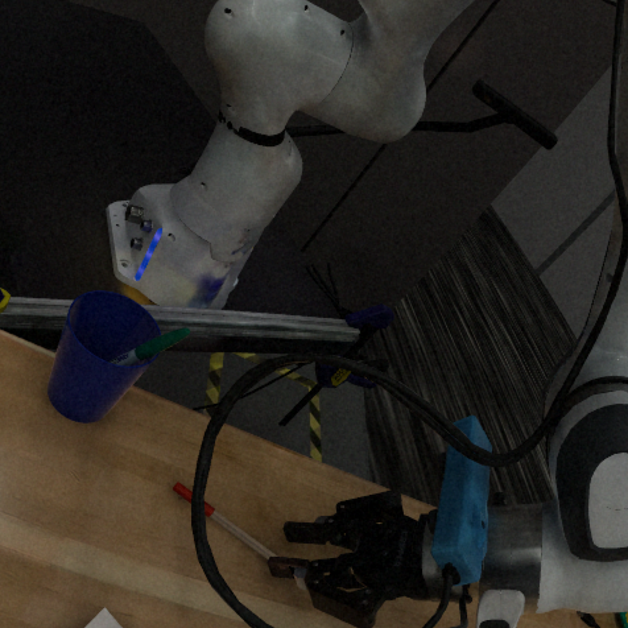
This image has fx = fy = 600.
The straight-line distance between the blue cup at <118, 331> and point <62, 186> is 37.3 cm.
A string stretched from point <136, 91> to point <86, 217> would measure 49.4 cm.
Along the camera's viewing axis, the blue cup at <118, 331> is 50.6 cm out.
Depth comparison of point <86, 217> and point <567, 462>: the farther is point <86, 217>.
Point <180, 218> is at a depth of 67.1 cm.
